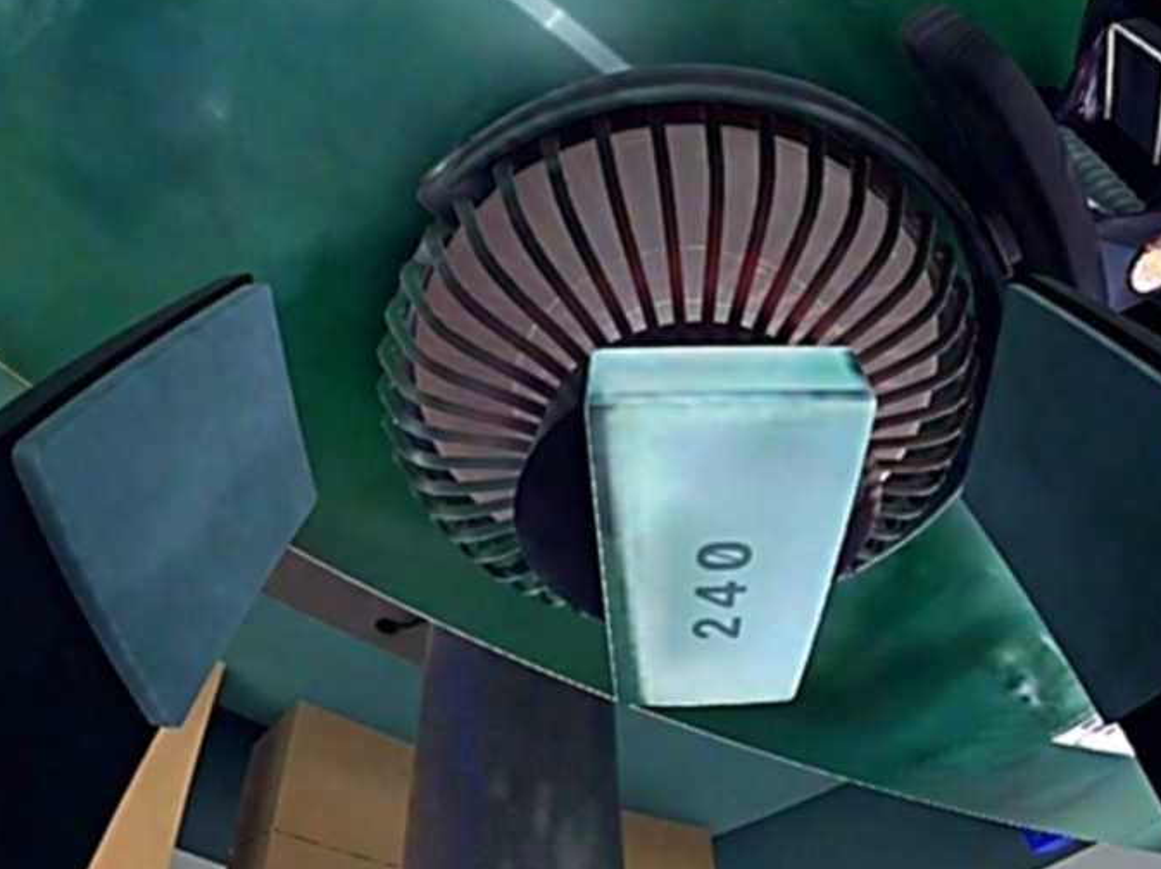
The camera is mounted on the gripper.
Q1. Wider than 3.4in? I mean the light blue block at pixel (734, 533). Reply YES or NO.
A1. NO.

